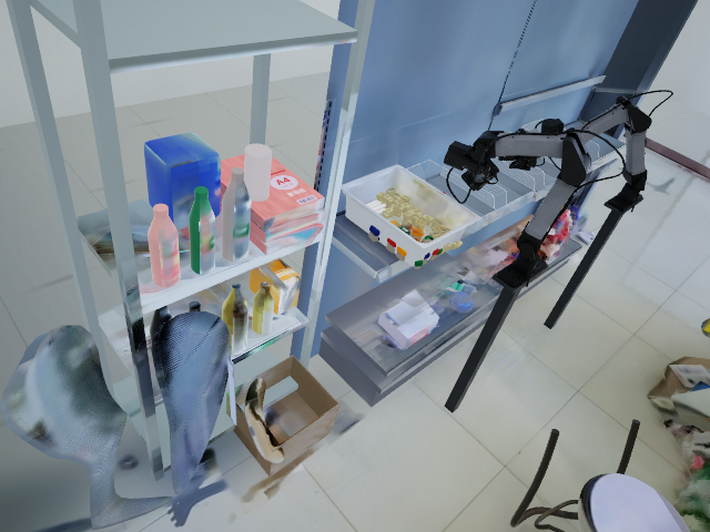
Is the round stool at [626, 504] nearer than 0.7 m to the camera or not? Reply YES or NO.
NO

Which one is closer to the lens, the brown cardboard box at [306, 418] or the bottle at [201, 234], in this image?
the bottle

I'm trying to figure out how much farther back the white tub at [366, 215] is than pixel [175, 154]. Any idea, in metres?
~0.28 m

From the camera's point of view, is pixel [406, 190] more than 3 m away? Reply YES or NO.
NO

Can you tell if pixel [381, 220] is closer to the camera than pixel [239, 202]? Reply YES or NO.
NO

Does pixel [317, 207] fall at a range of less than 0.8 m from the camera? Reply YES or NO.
NO

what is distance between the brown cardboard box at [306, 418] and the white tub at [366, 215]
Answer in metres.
~0.85 m

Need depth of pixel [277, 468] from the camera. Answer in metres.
~1.78 m

